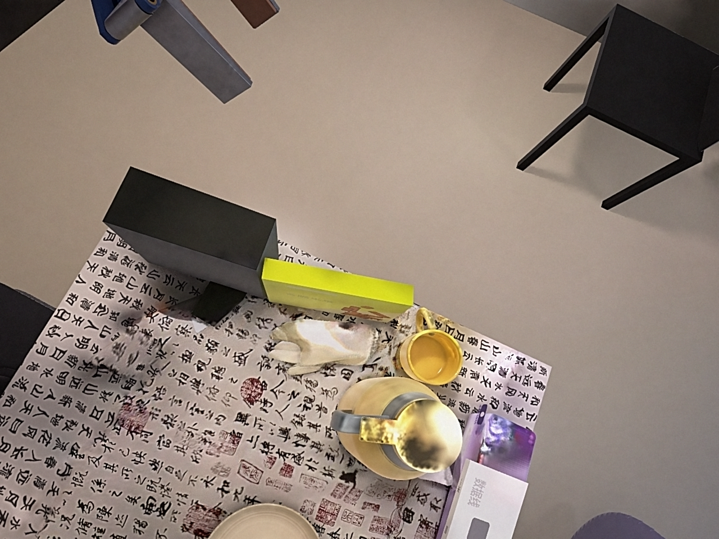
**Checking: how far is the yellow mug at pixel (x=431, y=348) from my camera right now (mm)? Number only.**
867

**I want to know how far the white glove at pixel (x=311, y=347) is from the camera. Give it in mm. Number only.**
811

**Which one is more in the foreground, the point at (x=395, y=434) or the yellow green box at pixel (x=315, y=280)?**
point at (x=395, y=434)

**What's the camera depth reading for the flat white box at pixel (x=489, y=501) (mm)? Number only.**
712

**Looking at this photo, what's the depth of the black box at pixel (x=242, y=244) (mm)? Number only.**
641

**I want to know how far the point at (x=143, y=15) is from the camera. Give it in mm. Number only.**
209

